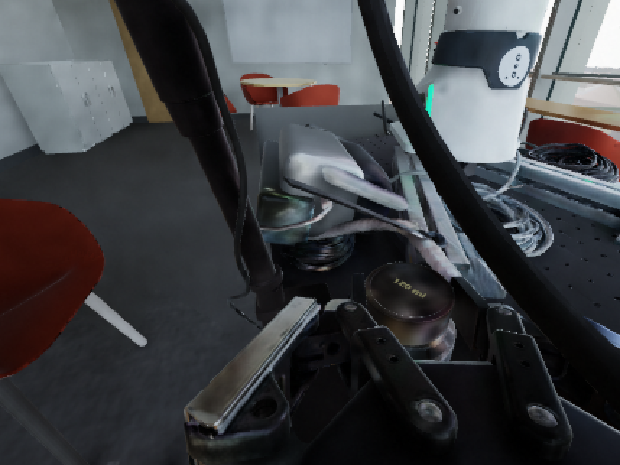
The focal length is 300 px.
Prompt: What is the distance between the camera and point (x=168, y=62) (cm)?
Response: roughly 14.4 cm

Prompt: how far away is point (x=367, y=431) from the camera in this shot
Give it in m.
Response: roughly 0.067 m

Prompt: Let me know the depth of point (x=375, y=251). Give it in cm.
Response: roughly 32.2 cm

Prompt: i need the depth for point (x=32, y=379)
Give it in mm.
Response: roughly 1270 mm

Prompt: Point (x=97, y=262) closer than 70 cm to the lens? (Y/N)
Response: N

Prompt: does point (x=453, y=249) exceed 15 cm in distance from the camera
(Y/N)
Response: Y

